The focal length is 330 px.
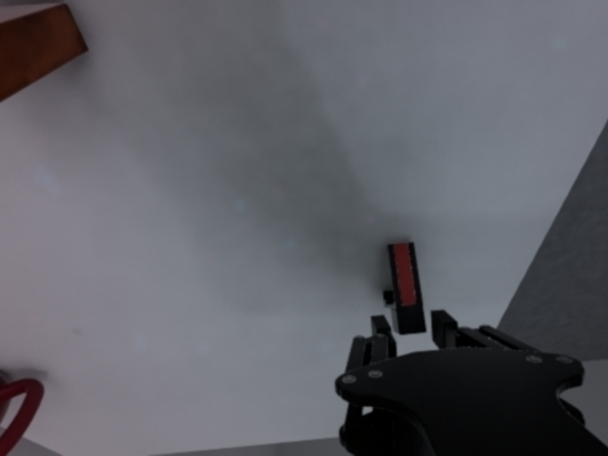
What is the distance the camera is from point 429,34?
12.4 cm

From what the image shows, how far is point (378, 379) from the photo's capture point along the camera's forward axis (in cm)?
11.8

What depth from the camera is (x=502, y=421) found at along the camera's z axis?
0.090 meters

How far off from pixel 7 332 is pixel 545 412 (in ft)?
1.058

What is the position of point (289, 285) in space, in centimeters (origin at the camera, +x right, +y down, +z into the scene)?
(-0.9, 3.9, 22.3)

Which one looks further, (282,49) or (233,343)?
(233,343)

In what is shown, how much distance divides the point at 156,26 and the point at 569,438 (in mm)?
180

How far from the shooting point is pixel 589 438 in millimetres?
80

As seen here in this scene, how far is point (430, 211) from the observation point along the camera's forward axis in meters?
0.182

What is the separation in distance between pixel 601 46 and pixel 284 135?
0.135 metres

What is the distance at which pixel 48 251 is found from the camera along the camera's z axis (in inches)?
7.75

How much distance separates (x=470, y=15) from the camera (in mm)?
119

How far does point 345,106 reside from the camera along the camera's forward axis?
0.466 feet

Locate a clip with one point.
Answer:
(406, 311)

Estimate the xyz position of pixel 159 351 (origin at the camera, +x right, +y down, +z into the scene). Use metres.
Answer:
(-0.116, 0.100, 0.275)

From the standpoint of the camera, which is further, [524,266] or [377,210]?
[524,266]

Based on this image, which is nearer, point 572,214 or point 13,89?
point 13,89

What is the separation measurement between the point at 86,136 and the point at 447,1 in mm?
156
